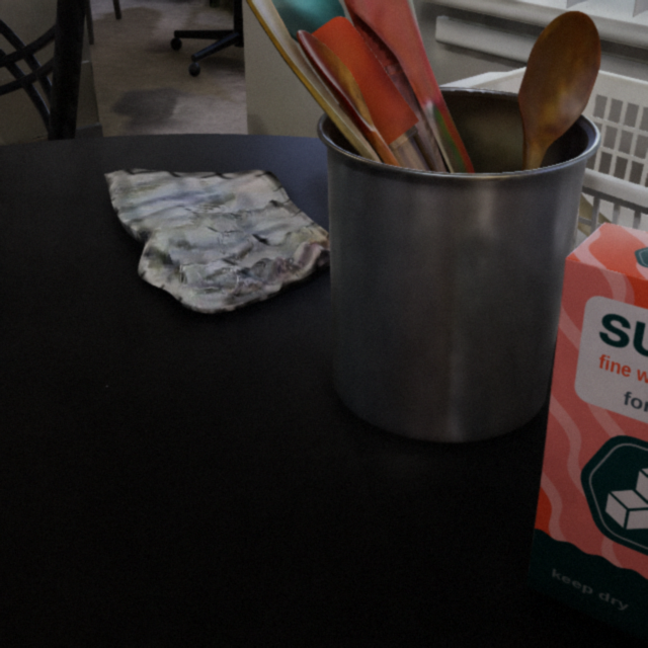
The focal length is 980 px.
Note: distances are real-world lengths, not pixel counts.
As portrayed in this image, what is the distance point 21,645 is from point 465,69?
74.7 cm

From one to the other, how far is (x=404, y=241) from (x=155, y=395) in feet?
0.618

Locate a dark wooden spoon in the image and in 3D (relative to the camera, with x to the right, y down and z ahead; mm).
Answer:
[563, 42], at (125, -147, 511)

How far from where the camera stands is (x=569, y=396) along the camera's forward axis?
0.381m

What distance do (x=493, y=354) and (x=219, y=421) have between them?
15.8 cm

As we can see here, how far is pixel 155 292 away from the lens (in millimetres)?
687

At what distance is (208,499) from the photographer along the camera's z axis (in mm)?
492

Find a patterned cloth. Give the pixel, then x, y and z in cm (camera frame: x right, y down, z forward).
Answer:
(186,247), at (-10.0, -5.6, 71.3)

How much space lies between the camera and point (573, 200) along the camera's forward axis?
1.602 ft

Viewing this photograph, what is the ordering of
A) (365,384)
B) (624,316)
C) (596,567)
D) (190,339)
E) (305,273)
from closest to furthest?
(624,316)
(596,567)
(365,384)
(190,339)
(305,273)

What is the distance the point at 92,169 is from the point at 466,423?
1.672 feet

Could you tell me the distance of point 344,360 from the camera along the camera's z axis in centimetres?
54.5

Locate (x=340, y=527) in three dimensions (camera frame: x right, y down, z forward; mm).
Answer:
(8, 98, 474)

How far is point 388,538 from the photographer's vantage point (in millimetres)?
468

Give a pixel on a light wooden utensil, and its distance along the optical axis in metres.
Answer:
(284, 47), 0.450 metres

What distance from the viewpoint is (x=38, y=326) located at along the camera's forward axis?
0.645 metres

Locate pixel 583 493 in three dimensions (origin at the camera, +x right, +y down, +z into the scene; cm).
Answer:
(10.5, 6.9, 39.7)

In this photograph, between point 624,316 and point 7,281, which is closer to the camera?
point 624,316

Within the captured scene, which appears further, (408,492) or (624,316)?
(408,492)

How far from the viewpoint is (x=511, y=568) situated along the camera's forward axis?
45.0cm
